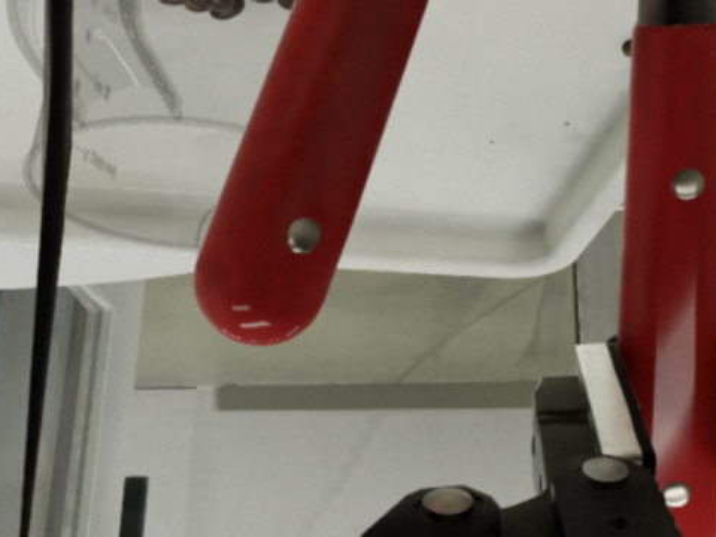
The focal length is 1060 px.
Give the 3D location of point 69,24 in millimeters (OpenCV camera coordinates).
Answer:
(-26, -22, 95)

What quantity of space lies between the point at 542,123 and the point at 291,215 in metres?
0.296

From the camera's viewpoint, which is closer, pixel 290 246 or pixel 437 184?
pixel 290 246

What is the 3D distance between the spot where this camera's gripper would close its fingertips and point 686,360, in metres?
0.011

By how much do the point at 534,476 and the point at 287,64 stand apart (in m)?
0.069

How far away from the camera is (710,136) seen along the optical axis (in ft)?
0.475

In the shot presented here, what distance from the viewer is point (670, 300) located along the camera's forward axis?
0.152m

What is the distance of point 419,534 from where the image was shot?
0.369ft

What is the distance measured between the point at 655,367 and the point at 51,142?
99mm

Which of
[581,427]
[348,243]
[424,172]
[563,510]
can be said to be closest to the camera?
[563,510]

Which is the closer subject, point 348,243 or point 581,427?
point 581,427

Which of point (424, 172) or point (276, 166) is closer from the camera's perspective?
point (276, 166)

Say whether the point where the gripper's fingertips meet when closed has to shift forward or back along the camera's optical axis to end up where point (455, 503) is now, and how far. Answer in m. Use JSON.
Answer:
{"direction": "back", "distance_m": 0.048}

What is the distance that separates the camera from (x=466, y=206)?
0.486 metres

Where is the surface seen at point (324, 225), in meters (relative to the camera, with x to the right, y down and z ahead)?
(-0.004, -0.005, 0.130)

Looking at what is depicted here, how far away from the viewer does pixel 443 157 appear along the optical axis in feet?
1.439

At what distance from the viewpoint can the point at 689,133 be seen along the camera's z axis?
0.145 meters

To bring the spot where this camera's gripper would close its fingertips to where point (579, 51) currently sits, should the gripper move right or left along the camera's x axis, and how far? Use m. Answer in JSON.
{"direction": "right", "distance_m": 0.027}

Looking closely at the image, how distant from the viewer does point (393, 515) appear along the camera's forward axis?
0.382ft

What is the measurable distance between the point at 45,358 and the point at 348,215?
1.98 inches

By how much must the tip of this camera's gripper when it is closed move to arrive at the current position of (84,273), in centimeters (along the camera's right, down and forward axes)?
(-20.3, -1.8, 44.0)

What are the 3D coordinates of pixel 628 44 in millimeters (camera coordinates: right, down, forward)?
(90, -75, 349)

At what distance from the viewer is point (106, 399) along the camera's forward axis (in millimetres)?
1873

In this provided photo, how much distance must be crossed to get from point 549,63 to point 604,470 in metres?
0.269

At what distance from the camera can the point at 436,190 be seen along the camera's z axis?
0.470m

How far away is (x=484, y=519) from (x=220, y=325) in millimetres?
40

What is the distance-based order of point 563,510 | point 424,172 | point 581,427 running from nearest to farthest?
1. point 563,510
2. point 581,427
3. point 424,172
